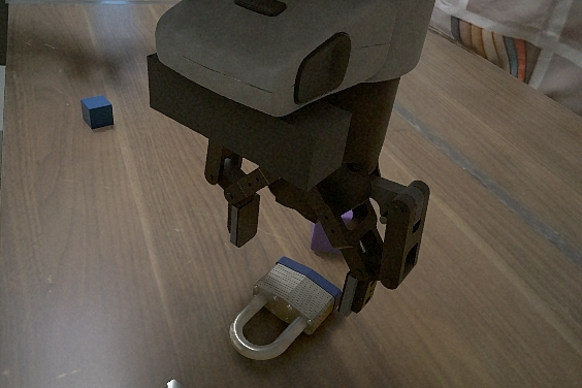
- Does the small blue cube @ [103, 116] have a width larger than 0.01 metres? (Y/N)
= Y
